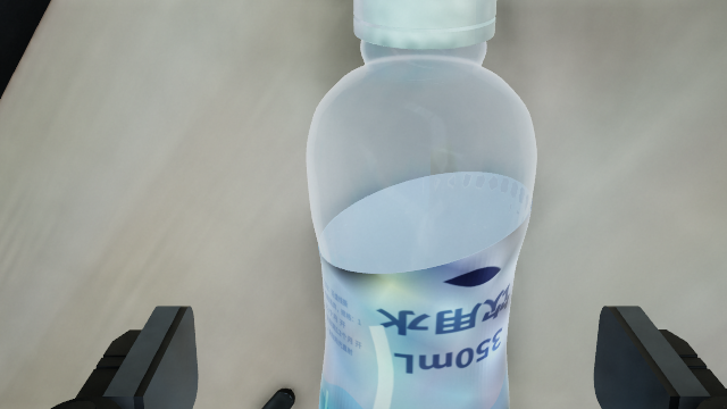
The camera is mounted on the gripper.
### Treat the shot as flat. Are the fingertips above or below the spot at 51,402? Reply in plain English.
In the shot, the fingertips are above the spot at 51,402.

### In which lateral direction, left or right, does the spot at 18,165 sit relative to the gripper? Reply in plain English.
To line up with the spot at 18,165, the gripper must shift left.

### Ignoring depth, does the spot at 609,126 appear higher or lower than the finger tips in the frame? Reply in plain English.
In the frame, the spot at 609,126 appears higher than the finger tips.

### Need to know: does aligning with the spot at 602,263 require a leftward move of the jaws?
nope

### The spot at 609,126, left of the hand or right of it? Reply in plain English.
Relative to the gripper, the spot at 609,126 is on the right.

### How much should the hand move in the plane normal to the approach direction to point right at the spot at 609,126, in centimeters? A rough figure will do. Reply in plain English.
In gripper coordinates, pointing the fingers straight at the spot at 609,126 calls for a shift of 6 centimeters right and 4 centimeters up.

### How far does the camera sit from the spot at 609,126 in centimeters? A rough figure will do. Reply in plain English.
Relative to the camera, the spot at 609,126 sits at a depth of 20 centimeters.

